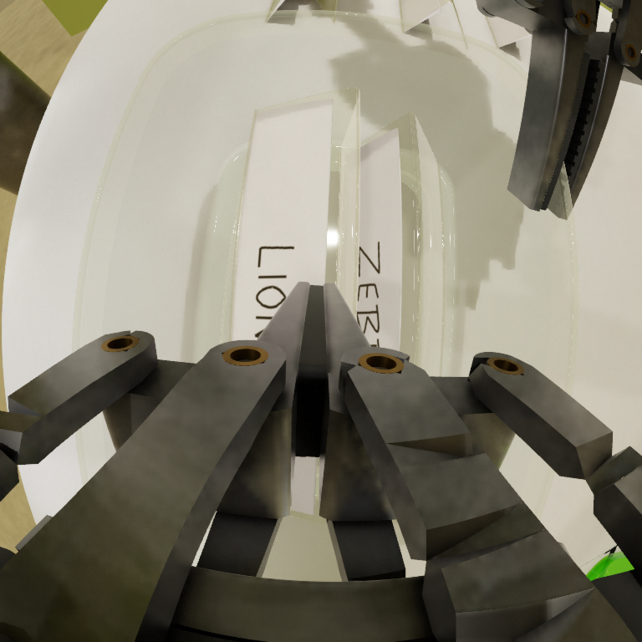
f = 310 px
Q1. From the camera, how far is the point at (554, 185) (centimeters)? Answer in JSON.
A1. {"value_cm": 8}

Q2. Which is farther out, the point at (48, 158) or the point at (35, 431)? Answer in JSON.
A2. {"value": "point at (48, 158)"}

Q3. Give an estimate of the distance between the point at (627, 227) and the point at (389, 11). Answer in centimeters. Answer in JSON.
A3. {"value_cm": 30}

